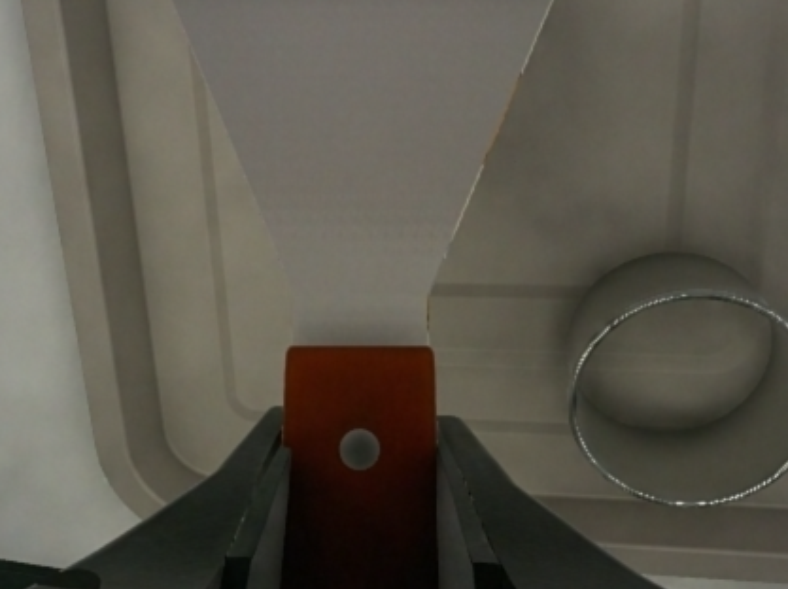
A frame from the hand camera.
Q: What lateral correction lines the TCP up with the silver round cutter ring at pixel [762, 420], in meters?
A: Right: 0.107 m
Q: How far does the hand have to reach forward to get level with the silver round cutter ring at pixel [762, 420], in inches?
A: 1.9 in
